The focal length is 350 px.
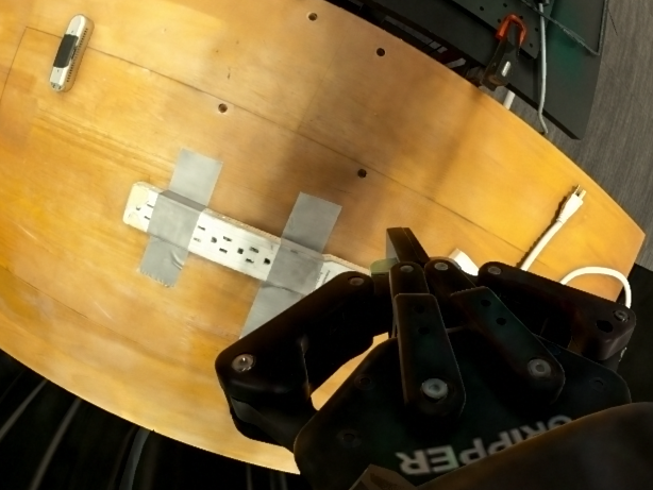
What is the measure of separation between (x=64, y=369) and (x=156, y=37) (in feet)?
1.473

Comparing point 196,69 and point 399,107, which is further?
point 399,107

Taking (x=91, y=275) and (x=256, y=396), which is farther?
(x=91, y=275)

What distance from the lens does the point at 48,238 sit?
0.335 metres

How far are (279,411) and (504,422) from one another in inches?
1.99

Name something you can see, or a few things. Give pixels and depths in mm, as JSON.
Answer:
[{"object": "white power cord", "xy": [568, 210], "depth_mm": 381}, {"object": "white power strip", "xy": [221, 234], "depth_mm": 332}, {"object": "duct tape", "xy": [164, 263], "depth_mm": 361}]

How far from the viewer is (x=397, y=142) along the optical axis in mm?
355

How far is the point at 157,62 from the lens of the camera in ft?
0.985

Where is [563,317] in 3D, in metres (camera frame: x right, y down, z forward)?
(0.075, 0.024, 0.093)

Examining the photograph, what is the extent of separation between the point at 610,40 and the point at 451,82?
5.189ft

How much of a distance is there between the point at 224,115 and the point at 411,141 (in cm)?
19.6

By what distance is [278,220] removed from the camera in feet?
1.191

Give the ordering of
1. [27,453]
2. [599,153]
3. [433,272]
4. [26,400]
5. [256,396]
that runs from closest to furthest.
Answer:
[256,396] → [433,272] → [27,453] → [26,400] → [599,153]

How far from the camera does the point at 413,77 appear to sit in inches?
13.23

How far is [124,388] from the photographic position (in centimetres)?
40.1

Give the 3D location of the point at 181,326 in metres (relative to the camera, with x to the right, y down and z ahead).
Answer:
(-0.171, 0.098, 0.384)

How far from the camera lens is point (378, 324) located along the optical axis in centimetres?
11.8

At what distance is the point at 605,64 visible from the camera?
1.087 metres
